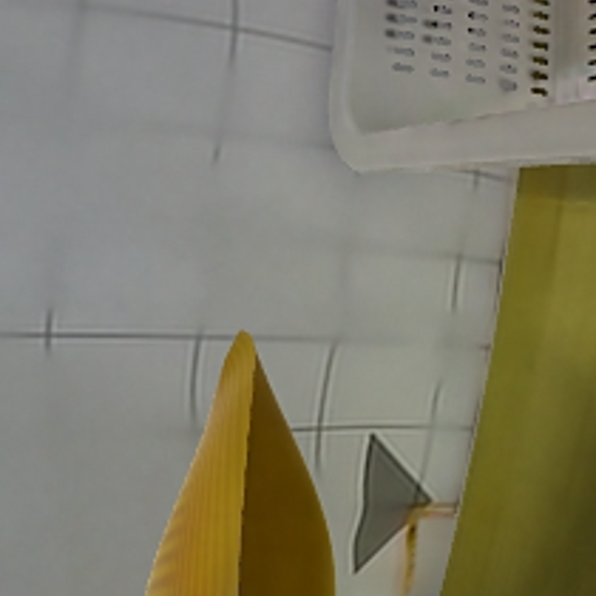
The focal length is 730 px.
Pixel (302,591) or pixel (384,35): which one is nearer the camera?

pixel (302,591)

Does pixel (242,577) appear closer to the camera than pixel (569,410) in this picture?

yes

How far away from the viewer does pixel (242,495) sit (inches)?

6.4 inches

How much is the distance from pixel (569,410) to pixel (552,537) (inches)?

2.4 inches

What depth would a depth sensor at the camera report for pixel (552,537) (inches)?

12.4 inches

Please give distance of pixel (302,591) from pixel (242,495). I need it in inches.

1.0 inches

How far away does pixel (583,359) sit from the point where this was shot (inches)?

12.1 inches

